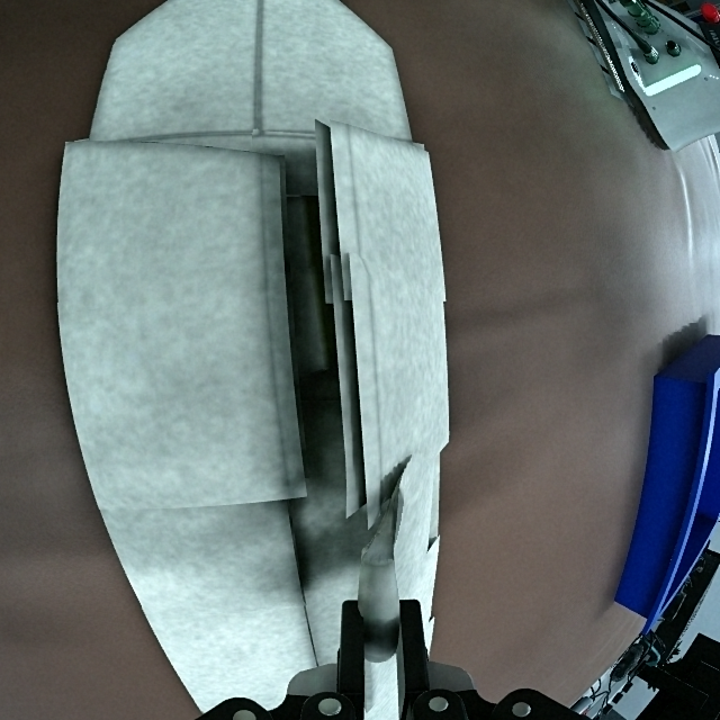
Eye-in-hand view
- nearer to lens (the spot at pixel (529,624) / the spot at pixel (515,25)): The spot at pixel (515,25).
- the spot at pixel (432,449) depth value: 144 millimeters.
- nearest to cam (the spot at pixel (500,86)|the spot at pixel (177,80)): The spot at pixel (177,80).
- the spot at pixel (515,25) / the spot at pixel (500,86) distance: 90 millimeters.
